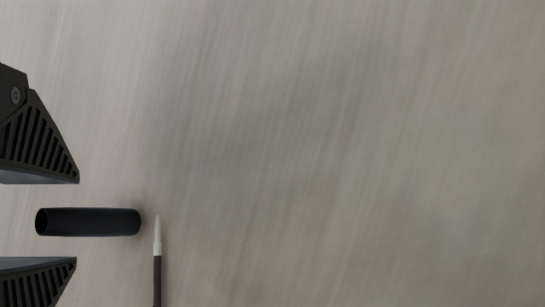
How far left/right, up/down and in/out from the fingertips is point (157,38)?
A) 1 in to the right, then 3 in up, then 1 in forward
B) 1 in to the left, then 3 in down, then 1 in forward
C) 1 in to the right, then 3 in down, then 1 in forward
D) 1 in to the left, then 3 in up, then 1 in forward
A) 1 in to the right, then 3 in up, then 1 in forward
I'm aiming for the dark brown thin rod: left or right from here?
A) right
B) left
A) right
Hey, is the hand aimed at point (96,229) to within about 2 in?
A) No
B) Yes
B) Yes
